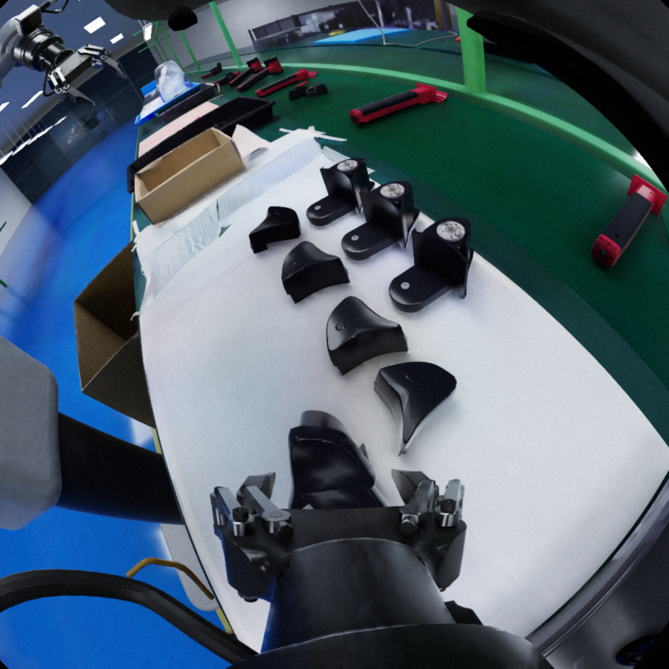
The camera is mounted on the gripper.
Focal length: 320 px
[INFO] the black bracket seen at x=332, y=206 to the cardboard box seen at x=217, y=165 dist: 302 mm
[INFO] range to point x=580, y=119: 457 mm
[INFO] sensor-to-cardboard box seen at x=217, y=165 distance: 532 mm
